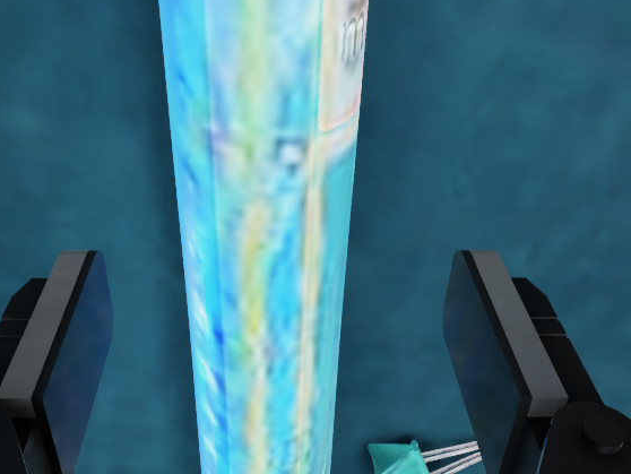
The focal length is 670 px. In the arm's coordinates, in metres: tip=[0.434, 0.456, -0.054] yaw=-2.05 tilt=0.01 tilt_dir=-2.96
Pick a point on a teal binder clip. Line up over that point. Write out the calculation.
Teal binder clip: pixel (395, 464)
Going straight down, the gripper lands at: (276, 209)
Gap right in the picture: about 0.048 m
Gap up in the picture: about -0.143 m
Picture right, in the arm's axes = (cos(yaw), sin(yaw)) = (cos(-2.05), sin(-2.05)) = (-0.461, -0.887)
Picture up, in the arm's axes = (-sin(yaw), cos(yaw)) = (0.887, -0.461)
Move = gap right * picture right + gap up * picture up = 0.048 * (-0.461, -0.887) + (-0.143) * (0.887, -0.461) = (-0.149, 0.023) m
Goal = tip + move = (0.434, 0.456) + (-0.149, 0.023) = (0.285, 0.479) m
Distance to move = sqrt((-0.149)^2 + 0.023^2) = 0.151 m
Lined up already (within 0.02 m)? 0.151 >= 0.02, so no
